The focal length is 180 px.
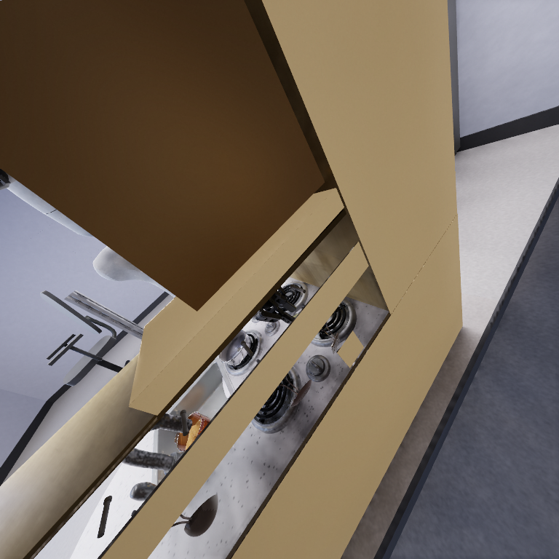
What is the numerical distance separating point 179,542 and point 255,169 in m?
0.58

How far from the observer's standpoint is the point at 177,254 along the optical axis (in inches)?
6.18

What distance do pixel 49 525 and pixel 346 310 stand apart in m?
0.46

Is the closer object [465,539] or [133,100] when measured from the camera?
[133,100]

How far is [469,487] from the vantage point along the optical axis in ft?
1.60

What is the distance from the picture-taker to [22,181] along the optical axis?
0.351 feet

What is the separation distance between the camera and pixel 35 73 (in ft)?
0.33

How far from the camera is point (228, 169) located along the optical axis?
0.540 ft

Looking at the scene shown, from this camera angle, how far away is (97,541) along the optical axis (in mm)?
389

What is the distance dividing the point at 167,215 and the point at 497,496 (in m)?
0.93

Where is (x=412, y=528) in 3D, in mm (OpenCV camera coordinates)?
(361, 675, 494)

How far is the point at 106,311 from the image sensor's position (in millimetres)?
625

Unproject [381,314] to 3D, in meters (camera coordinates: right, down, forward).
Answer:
(0.211, 0.073, 0.376)

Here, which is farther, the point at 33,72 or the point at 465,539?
the point at 465,539

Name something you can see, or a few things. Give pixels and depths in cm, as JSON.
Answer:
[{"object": "tap spout", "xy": [155, 462], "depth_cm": 30.9}, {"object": "hanging ladle", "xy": [203, 524], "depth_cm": 24.0}]

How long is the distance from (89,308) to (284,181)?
2.554 ft

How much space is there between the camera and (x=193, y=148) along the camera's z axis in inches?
5.80

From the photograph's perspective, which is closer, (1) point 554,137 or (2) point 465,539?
(2) point 465,539
